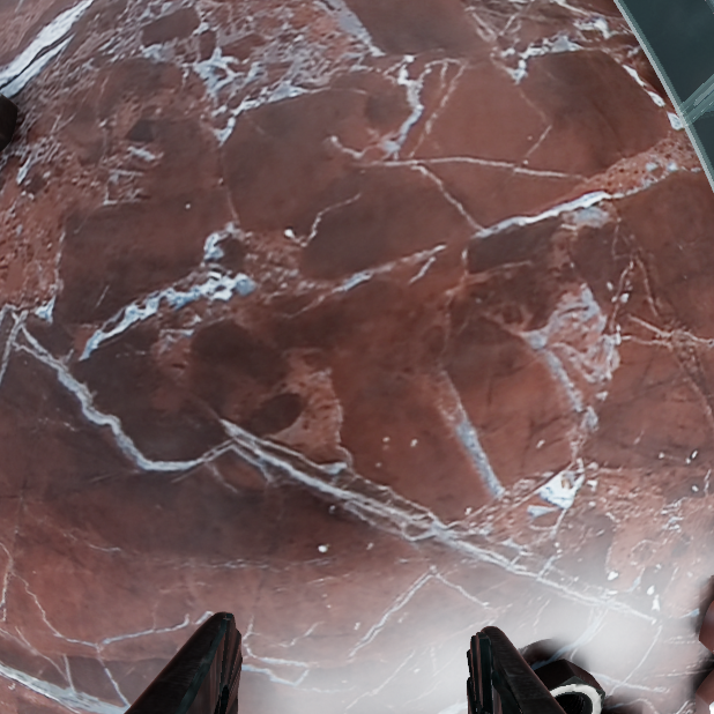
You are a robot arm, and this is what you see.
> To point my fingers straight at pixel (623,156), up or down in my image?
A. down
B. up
B. up
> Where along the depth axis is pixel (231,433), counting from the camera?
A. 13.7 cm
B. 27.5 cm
A. 13.7 cm
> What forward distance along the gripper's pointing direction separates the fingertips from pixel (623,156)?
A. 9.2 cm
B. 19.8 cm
A. 9.2 cm
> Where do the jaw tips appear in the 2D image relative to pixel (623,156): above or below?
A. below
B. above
A. below
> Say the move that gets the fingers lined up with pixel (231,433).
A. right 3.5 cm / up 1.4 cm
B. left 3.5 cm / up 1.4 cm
B. left 3.5 cm / up 1.4 cm
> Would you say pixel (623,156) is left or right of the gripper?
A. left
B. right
B. right
